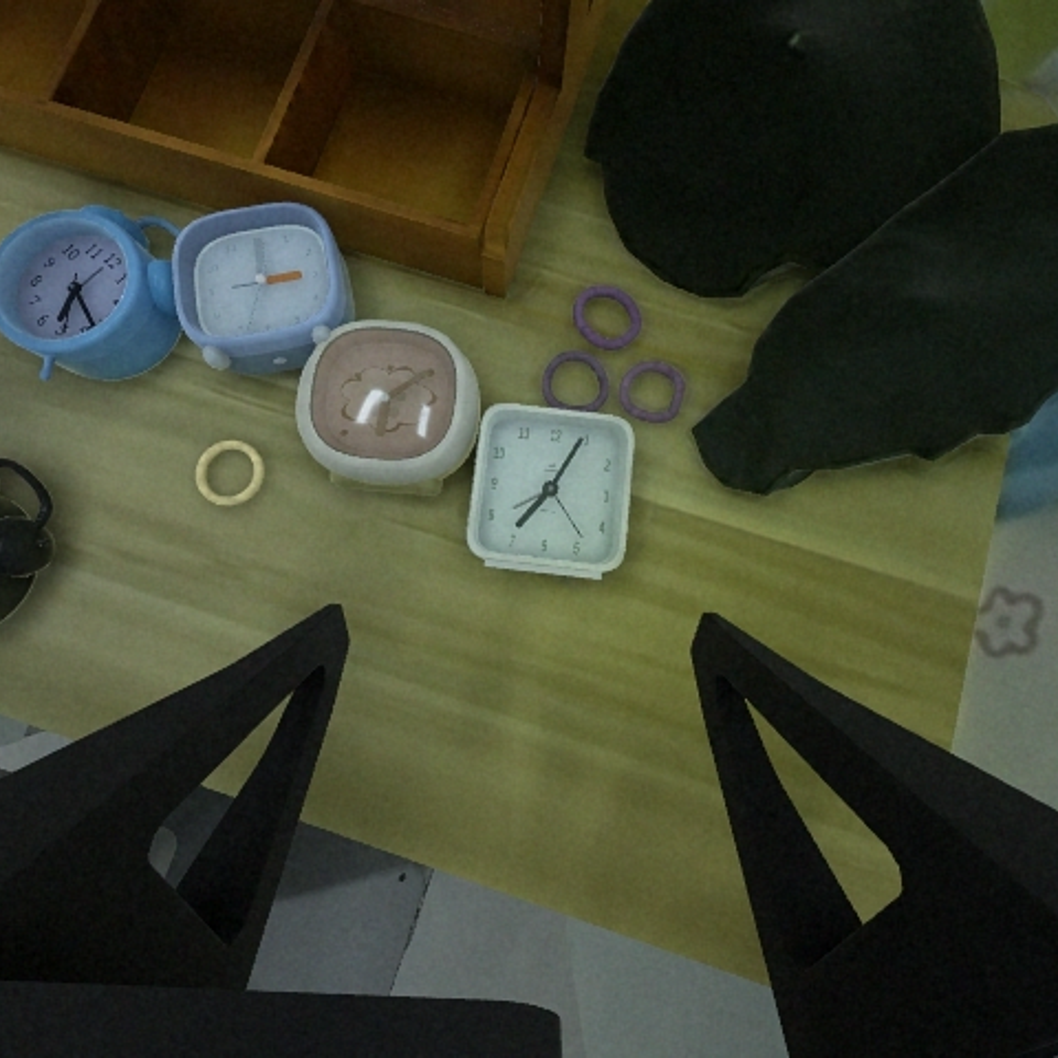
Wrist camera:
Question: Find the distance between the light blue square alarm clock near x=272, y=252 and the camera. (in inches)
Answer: 10.2

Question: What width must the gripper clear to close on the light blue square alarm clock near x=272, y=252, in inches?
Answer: 3.7

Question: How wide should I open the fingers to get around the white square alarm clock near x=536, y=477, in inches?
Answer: 3.3

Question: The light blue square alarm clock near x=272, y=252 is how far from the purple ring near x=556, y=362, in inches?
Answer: 6.9

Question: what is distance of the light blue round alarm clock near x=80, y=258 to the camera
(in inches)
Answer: 10.0

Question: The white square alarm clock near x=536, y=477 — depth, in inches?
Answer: 9.5

